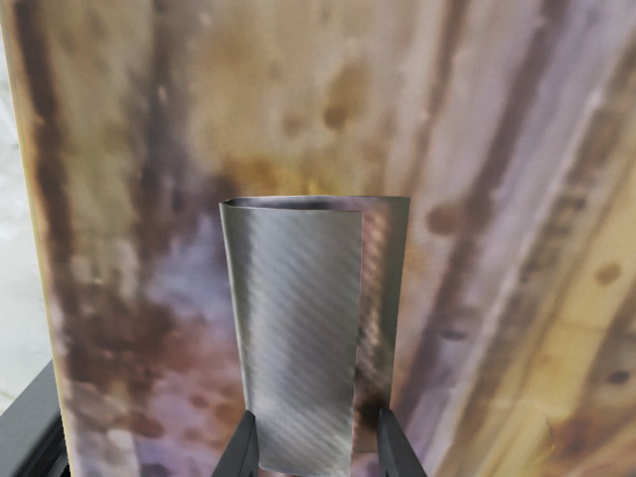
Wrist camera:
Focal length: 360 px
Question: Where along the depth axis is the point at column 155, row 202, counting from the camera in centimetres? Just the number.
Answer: 14.3

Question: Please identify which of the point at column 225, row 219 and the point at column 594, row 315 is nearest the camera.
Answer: point at column 225, row 219

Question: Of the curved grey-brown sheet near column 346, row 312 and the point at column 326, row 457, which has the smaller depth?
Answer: curved grey-brown sheet near column 346, row 312

